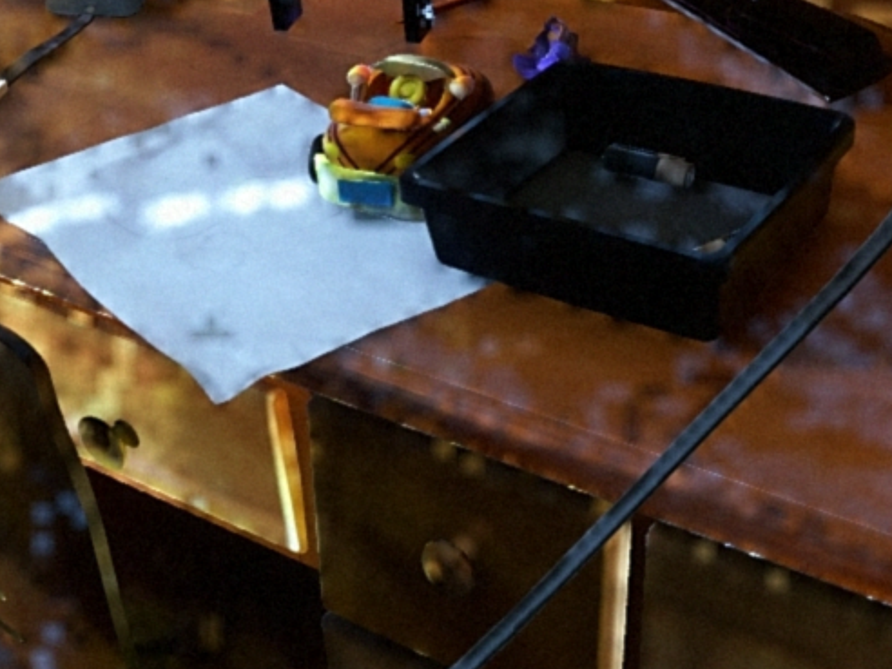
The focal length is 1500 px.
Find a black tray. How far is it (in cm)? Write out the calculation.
Pixel: (581, 240)
Opposite edges: (446, 137), (810, 237)
Apparent size = sqrt((810 - 446)^2 + (237 - 137)^2) = 377 px
Real size ≈ 18.5 cm
Distance = focal length * real size / apparent size = 1500 * 18.5 / 377 = 73.6 cm
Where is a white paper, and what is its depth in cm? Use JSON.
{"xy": [260, 258], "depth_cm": 77.5}
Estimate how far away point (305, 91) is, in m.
0.960
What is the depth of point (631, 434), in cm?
63.2
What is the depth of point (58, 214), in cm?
82.0
